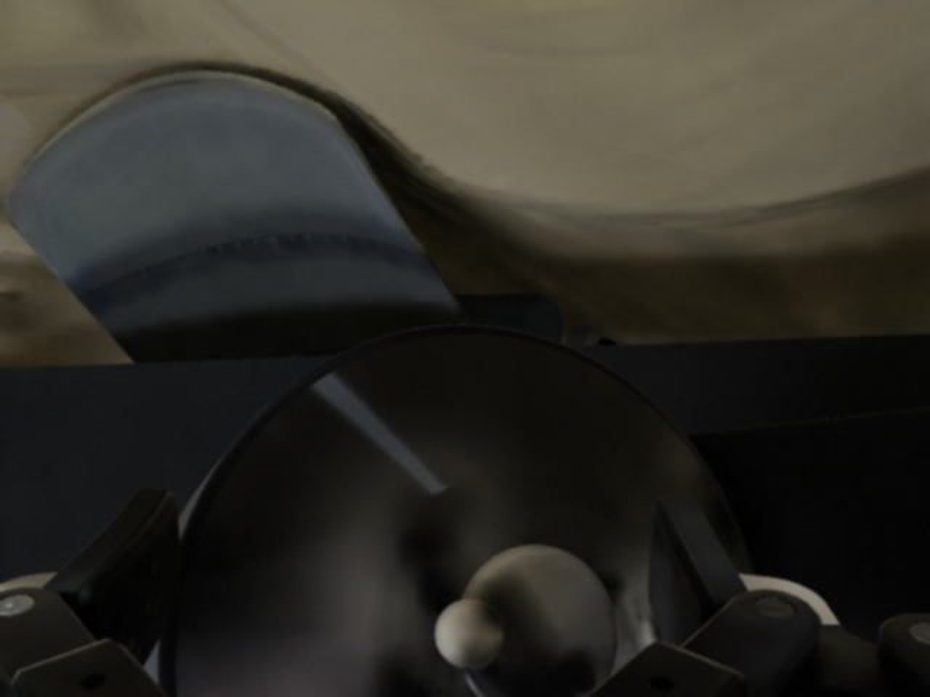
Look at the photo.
Q: Check whether the end effector's approach axis comes within 50 mm of the spot at pixel (x=897, y=587).
A: No
Q: How much space is there between your fingertips and the spot at pixel (x=471, y=44), in mm?
A: 355 mm
Q: How far to go forward till I'm level with the spot at pixel (x=897, y=587), in mm?
A: 26 mm
Q: From the tips of the fingers, how far forward along the approach axis is the spot at pixel (x=923, y=19), in mm?
A: 257 mm
Q: What's the image-vertical offset of the spot at pixel (x=923, y=19) from the gripper's line in the wrist camera, in mm?
A: Up by 117 mm
Q: so is the spot at pixel (x=923, y=19) left of the tool tip or what
A: No
